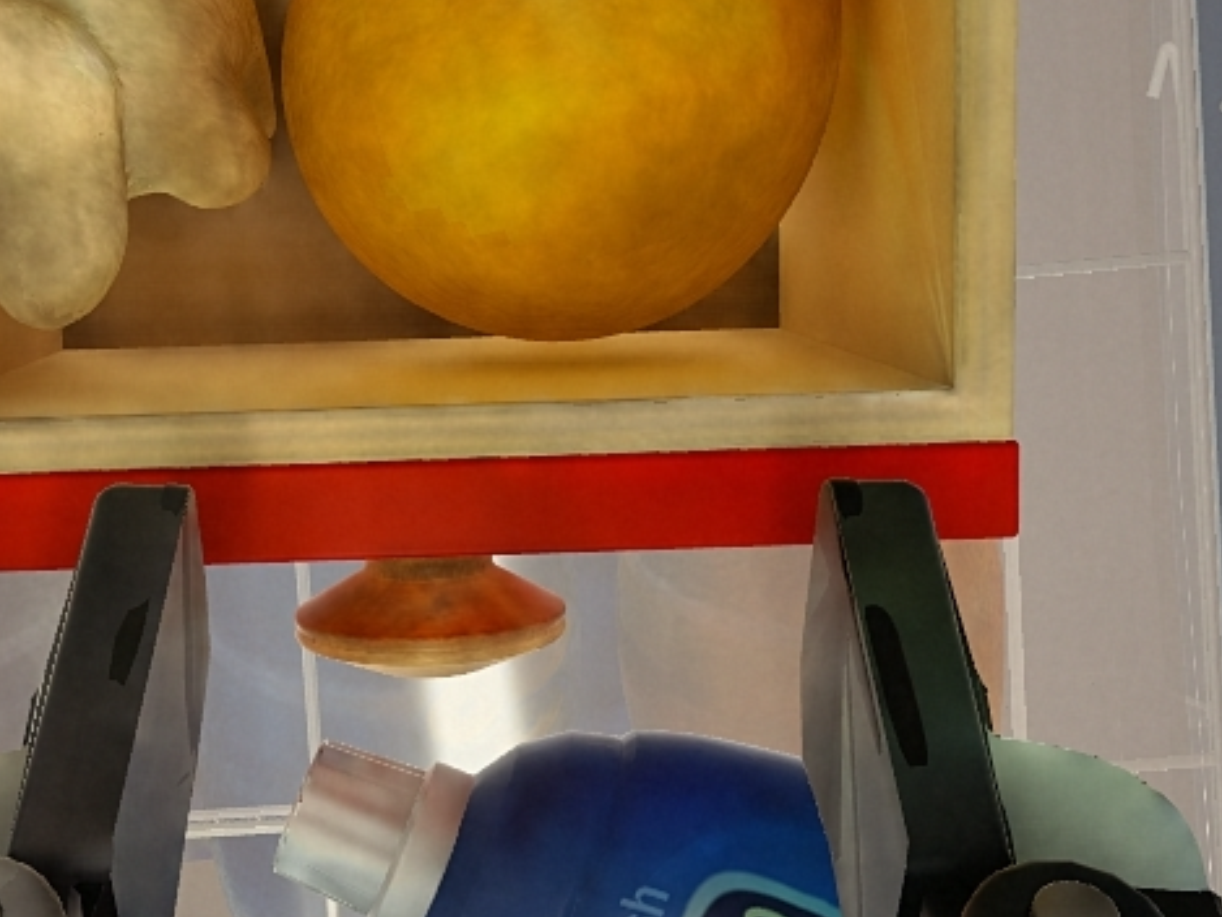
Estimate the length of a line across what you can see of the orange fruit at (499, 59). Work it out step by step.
Physical size ≈ 6.2 cm
Edge pixels: (282, 59), (838, 59)
Size in the image = 838 − 282 = 556 px
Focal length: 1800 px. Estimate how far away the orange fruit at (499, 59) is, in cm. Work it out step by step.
Distance = focal length × physical size / size in the image = 1800 × 6.2 / 556 = 20.1 cm
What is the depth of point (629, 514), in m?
0.169
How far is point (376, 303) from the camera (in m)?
0.252
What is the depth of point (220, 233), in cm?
25.0
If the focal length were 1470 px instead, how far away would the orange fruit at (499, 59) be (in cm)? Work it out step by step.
Distance = focal length × physical size / size in the image = 1470 × 6.2 / 556 = 16.4 cm
